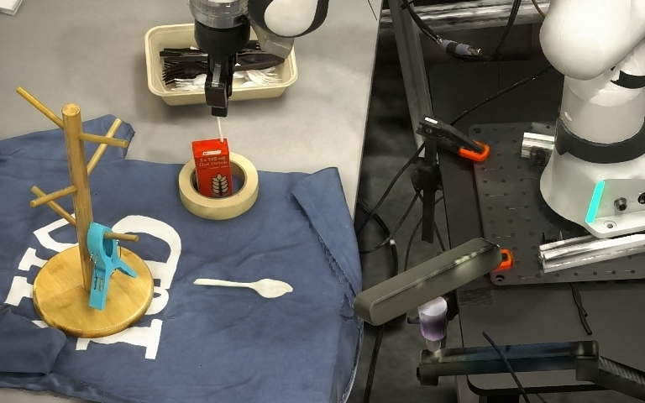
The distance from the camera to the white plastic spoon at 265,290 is 9.4 ft.
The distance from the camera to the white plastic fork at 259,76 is 10.3 ft.
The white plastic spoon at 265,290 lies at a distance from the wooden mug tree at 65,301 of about 0.9 ft.
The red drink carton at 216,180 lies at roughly 9.7 ft from the camera.
